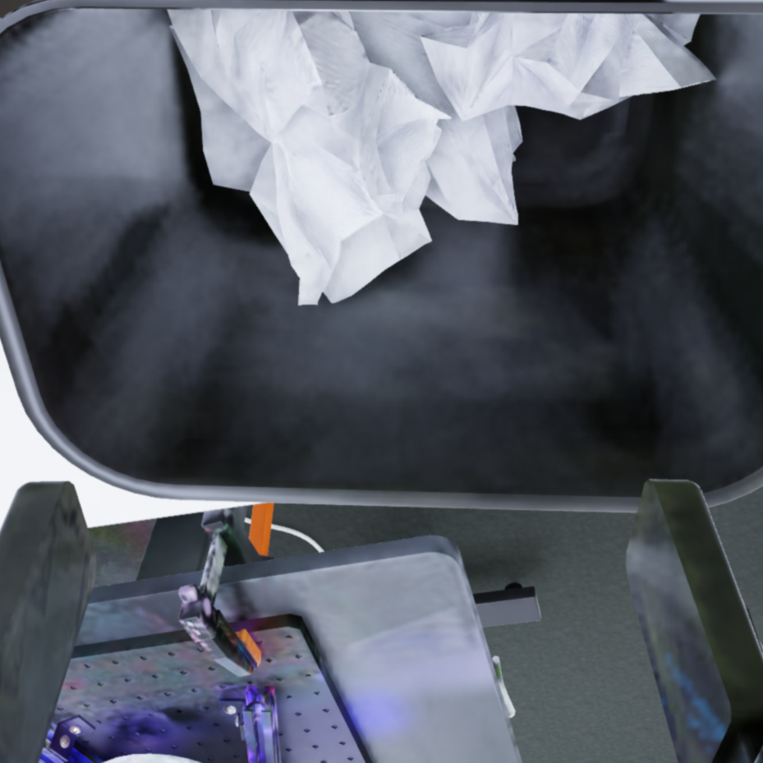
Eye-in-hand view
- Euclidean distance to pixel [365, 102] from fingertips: 14.8 cm
